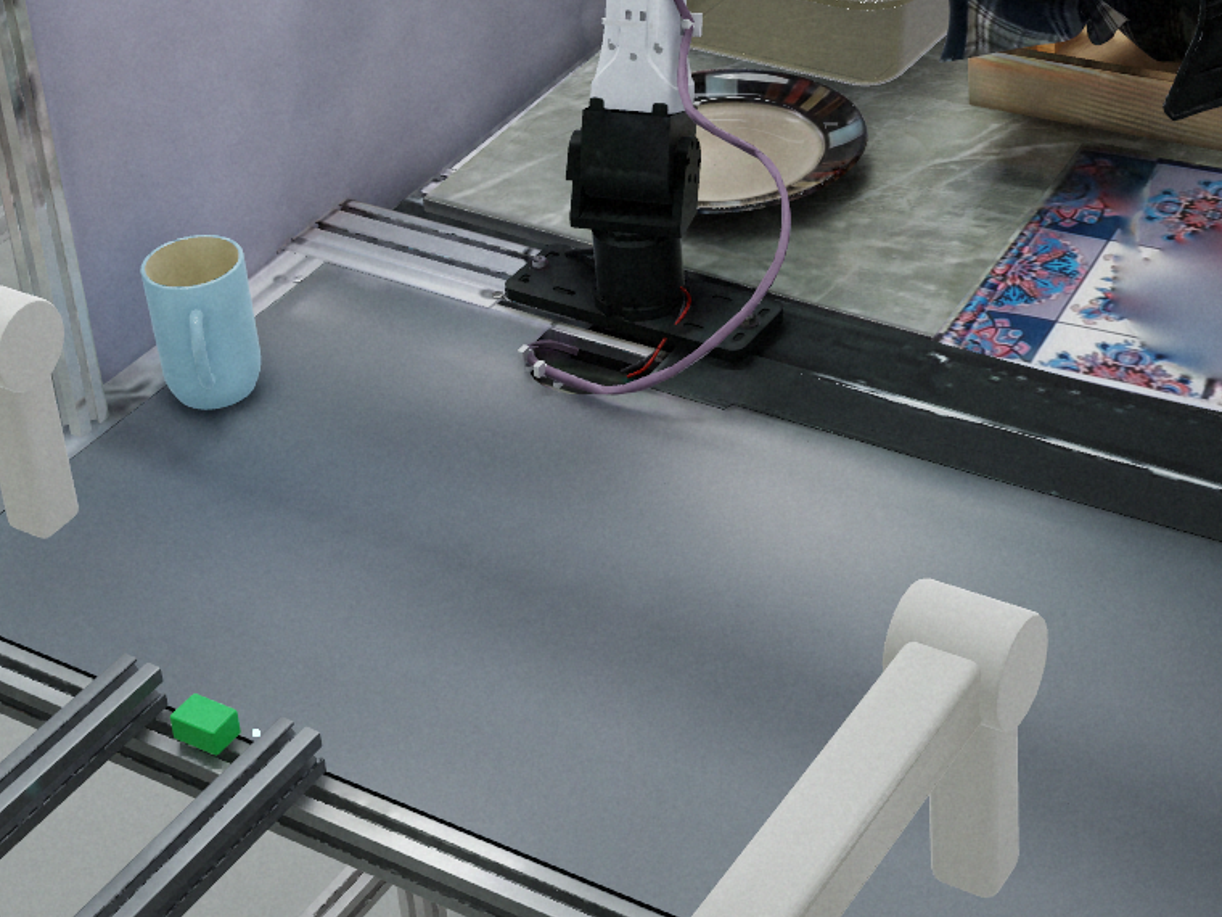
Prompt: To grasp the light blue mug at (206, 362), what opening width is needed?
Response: 7 centimetres.

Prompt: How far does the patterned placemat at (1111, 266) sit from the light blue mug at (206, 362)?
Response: 65 centimetres.

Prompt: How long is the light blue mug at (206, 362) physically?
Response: 12 centimetres.

